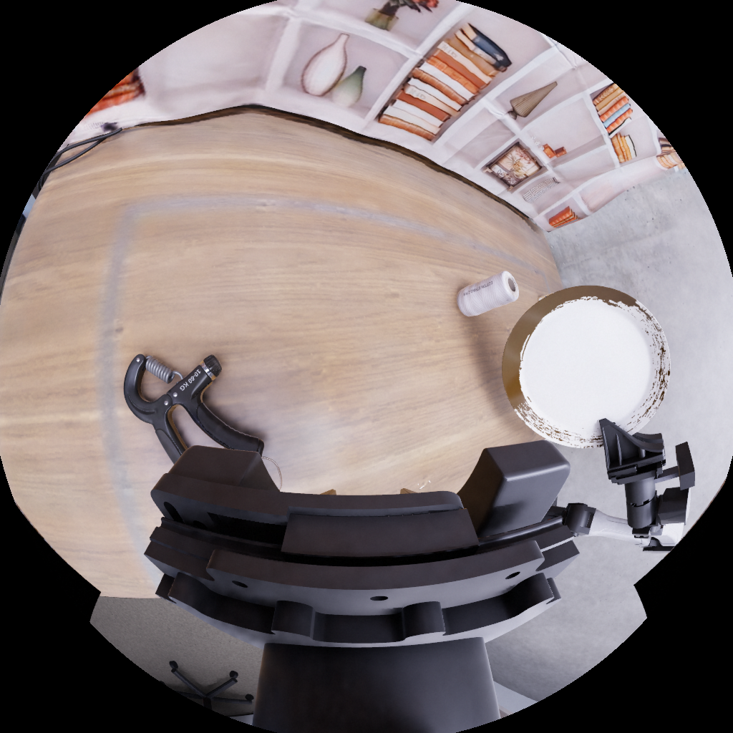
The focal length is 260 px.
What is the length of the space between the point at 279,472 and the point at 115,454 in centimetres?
18.0

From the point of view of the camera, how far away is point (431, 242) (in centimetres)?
41.0

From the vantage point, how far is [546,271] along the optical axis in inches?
28.29

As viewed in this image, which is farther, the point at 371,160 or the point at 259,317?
the point at 371,160

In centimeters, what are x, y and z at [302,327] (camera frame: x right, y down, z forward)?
(-7.1, -4.3, 28.0)

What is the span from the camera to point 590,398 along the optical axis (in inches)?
10.85

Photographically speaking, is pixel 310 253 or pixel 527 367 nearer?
pixel 310 253

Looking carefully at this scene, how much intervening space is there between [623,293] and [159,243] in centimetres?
52.4

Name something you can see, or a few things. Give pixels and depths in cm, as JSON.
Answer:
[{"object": "white plate", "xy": [559, 341], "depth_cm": 27.9}, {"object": "white thread spool", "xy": [471, 295], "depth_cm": 38.1}, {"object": "black grip strengthener", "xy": [190, 393], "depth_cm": 19.6}]

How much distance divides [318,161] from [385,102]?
6.45 inches

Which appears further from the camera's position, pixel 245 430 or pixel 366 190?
pixel 366 190

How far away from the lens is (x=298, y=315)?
279mm

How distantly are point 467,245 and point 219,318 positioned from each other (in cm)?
47.2

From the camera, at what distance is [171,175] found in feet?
0.683

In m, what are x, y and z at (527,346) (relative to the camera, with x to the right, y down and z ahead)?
(0.225, -0.028, 0.316)

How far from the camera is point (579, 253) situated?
2.349ft

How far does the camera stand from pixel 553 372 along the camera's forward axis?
30.4cm

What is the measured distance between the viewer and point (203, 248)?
0.231 metres
